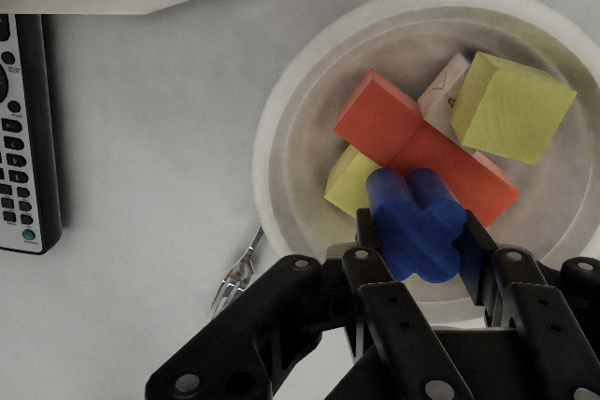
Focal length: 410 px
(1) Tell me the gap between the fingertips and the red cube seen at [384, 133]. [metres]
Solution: 0.044 metres
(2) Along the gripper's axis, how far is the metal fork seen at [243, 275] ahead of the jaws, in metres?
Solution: 0.070 metres
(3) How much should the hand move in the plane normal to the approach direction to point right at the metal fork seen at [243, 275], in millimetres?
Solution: Left by 91 millimetres, down by 69 millimetres
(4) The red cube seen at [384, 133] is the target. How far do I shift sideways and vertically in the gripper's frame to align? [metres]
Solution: Left by 0.010 metres, up by 0.035 metres
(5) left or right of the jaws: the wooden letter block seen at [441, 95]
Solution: Right
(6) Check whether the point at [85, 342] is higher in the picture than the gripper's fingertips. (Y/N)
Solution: N
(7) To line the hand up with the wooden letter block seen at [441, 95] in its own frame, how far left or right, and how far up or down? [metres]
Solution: Right by 0.014 metres, up by 0.052 metres
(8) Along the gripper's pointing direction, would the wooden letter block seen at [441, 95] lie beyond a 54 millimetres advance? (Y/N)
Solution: N
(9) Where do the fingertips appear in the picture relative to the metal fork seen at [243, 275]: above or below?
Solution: Above
